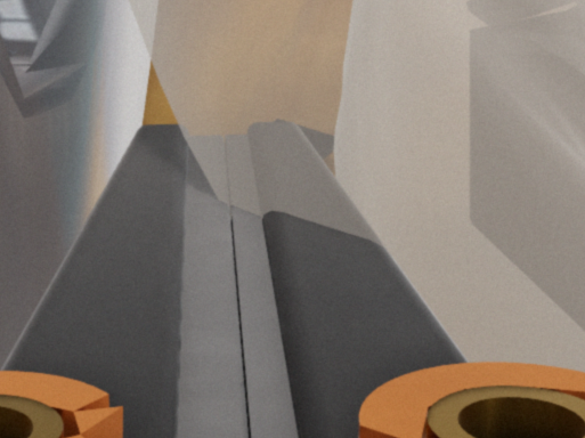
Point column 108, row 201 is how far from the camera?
Around 86 mm.

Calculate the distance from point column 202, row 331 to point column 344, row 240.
About 15 mm apart.

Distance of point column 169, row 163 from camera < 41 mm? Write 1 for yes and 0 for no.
0

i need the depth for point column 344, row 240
Roughly 77 mm.

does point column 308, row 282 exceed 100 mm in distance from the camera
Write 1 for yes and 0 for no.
0

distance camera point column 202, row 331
Point column 202, row 331 sits about 65 mm away.

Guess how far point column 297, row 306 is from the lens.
It's roughly 66 mm from the lens.

